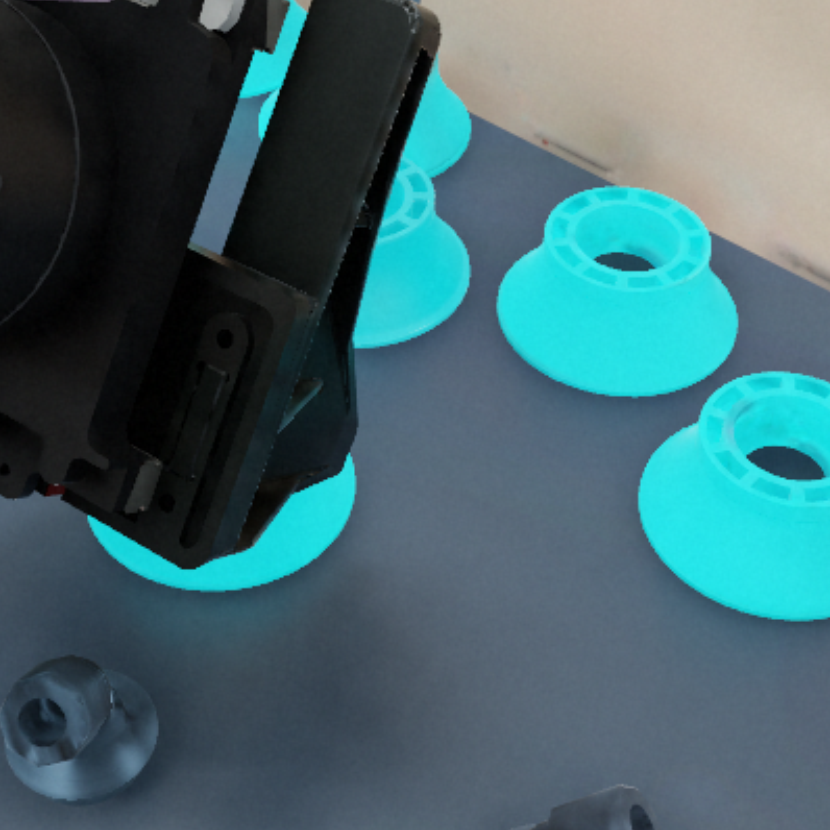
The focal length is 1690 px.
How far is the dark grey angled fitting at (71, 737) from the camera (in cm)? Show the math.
Physical size ≈ 2.6 cm
Edge pixels: (43, 795), (106, 669)
Size in pixels = √((106 - 43)² + (795 - 669)²) = 141 px
Distance from the camera = focal length × physical size / size in pixels = 1690 × 2.6 / 141 = 31.2 cm
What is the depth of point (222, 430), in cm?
28.0
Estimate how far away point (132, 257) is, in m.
0.266
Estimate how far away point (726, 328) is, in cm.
43.5
